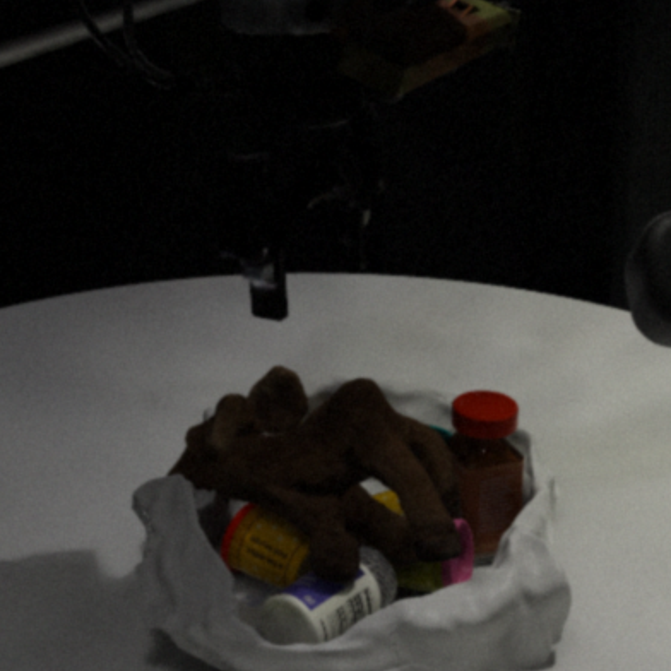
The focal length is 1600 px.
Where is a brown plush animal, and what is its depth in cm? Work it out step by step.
Pixel: (365, 428)
Edge pixels: (223, 395), (459, 556)
Size in pixels = √((459 − 223)² + (556 − 395)²) = 286 px
True size ≈ 18.1 cm
Depth = focal length × true size ÷ size in pixels = 1600 × 18.1 ÷ 286 = 101.3 cm
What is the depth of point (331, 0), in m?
0.880
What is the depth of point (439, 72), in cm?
87.3
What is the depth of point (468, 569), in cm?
105.5
